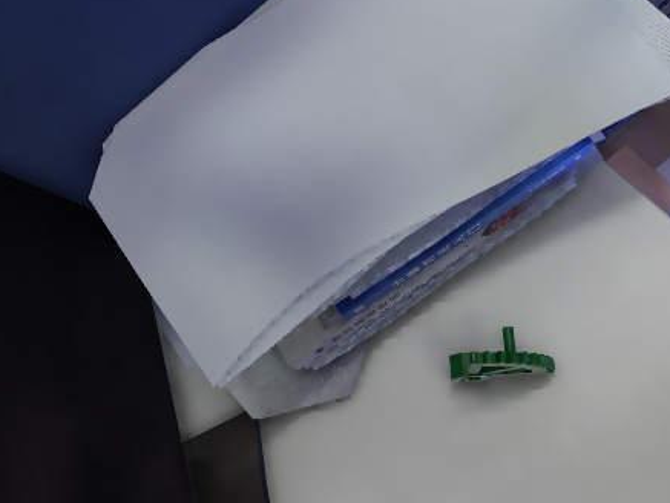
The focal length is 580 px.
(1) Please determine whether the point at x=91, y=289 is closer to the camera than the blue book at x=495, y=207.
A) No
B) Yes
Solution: A
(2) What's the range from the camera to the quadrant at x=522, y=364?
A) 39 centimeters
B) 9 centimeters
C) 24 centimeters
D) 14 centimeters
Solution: A
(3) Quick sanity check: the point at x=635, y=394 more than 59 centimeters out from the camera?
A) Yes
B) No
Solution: B
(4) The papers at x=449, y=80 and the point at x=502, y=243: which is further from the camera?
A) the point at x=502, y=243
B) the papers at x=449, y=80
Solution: A
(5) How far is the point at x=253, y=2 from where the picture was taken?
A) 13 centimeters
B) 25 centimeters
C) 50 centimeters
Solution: C
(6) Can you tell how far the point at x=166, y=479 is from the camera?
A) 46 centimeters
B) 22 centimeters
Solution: A
